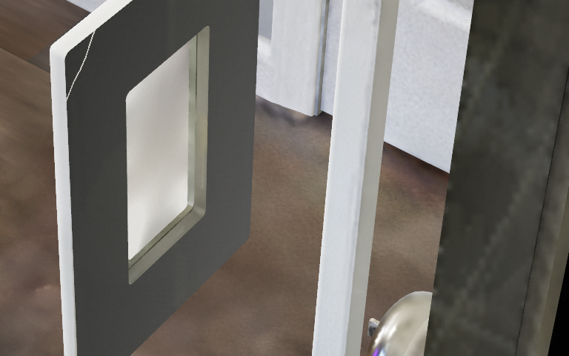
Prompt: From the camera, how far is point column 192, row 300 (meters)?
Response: Approx. 2.22 metres.

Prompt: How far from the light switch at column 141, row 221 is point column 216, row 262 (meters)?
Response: Approx. 0.05 metres.

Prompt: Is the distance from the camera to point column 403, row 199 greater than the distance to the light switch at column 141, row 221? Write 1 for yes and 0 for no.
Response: 1

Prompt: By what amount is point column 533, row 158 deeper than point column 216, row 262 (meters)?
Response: Approx. 0.09 metres.

